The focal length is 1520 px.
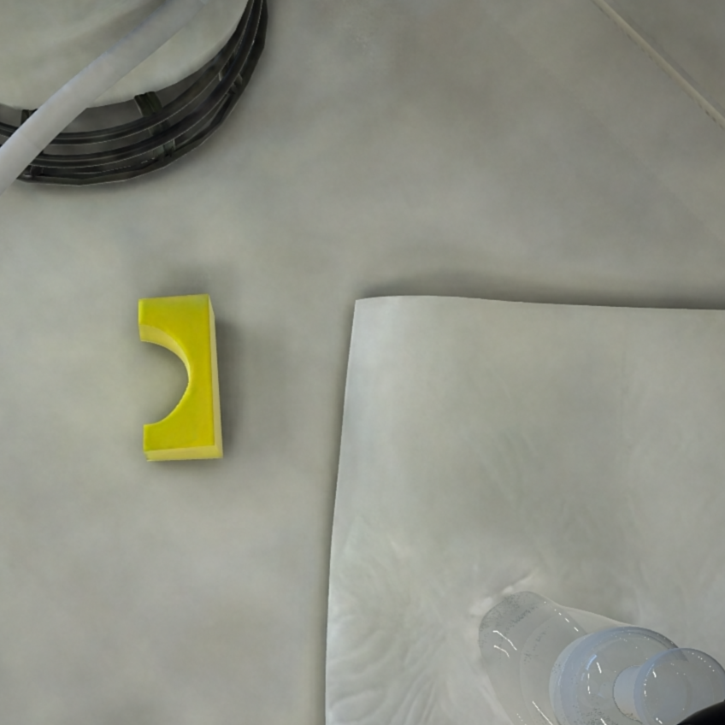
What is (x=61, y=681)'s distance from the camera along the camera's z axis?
605 mm

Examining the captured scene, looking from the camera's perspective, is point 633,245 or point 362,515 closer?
point 362,515

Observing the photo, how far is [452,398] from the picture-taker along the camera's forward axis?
62.0 cm

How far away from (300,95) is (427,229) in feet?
0.263

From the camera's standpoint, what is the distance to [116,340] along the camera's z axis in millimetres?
633

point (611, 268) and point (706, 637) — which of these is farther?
point (611, 268)

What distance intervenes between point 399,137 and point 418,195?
1.07 inches

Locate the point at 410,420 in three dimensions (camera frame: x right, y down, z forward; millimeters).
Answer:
(20, 23, 617)

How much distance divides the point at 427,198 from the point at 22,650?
0.829 ft

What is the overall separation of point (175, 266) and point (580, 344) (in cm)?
17.3

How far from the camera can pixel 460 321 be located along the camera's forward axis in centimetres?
62.1

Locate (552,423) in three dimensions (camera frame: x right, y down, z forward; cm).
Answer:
(7.9, 2.5, 62.9)

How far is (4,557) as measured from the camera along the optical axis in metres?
0.612

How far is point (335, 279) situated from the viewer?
25.42 inches

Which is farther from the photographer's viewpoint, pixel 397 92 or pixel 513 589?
pixel 397 92

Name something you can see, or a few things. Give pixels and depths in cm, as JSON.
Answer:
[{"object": "yellow block", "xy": [168, 438], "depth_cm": 59.5}, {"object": "black paper towel holder", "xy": [234, 78], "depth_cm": 63.7}, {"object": "white cable", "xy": [45, 115], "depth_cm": 52.3}, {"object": "clear bottle", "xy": [523, 666], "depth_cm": 55.1}]

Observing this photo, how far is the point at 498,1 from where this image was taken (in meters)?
0.676

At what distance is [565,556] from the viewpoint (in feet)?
2.043
